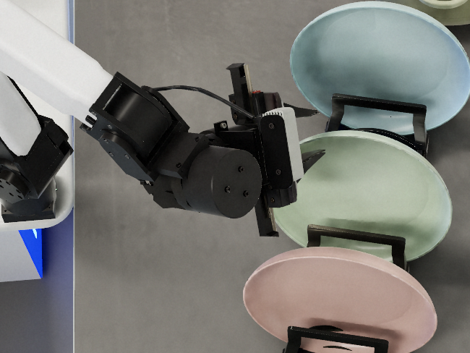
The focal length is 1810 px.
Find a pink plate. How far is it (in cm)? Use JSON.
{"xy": [370, 310], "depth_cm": 185.0}
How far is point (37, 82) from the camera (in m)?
1.618
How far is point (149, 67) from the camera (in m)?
2.057
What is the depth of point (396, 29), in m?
1.922
